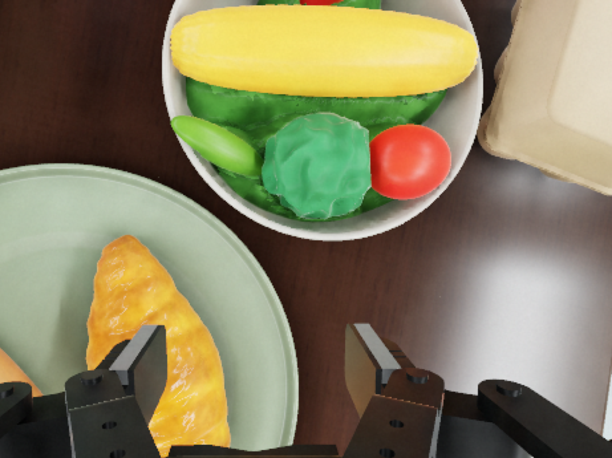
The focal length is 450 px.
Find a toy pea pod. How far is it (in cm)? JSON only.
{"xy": [222, 155], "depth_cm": 21.7}
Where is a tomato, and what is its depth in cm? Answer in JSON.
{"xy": [414, 169], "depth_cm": 22.0}
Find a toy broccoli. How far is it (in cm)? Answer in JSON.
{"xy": [304, 150], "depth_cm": 20.9}
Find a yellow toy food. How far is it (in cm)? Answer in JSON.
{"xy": [385, 52], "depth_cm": 21.5}
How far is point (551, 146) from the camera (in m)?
0.260
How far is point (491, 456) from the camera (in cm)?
9.7
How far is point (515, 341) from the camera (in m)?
0.309
